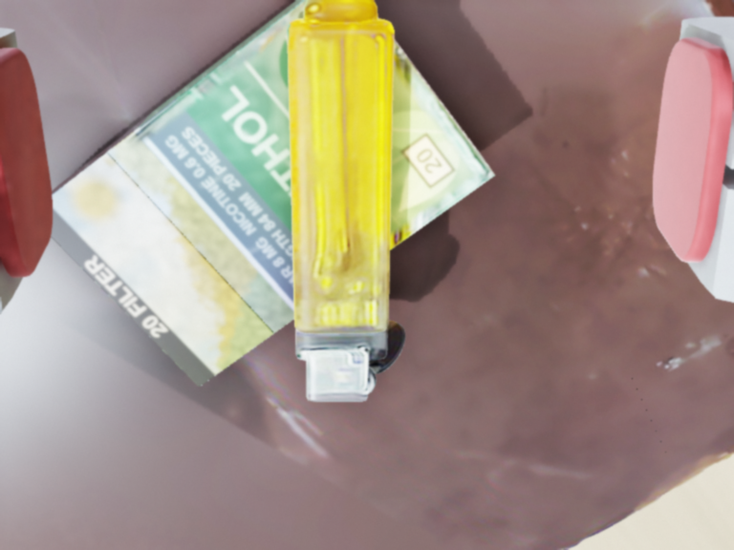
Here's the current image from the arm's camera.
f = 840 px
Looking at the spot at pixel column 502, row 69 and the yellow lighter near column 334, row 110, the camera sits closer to the yellow lighter near column 334, row 110.
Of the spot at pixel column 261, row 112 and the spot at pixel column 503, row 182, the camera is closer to the spot at pixel column 261, row 112.
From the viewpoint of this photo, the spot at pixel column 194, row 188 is 0.205 m away.
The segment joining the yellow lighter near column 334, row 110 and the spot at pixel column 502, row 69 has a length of 0.056 m.
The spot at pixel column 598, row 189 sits 0.233 m from the camera.
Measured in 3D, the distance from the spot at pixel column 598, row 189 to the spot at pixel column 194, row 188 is 0.110 m.
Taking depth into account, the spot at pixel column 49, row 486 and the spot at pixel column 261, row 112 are 0.143 m apart.
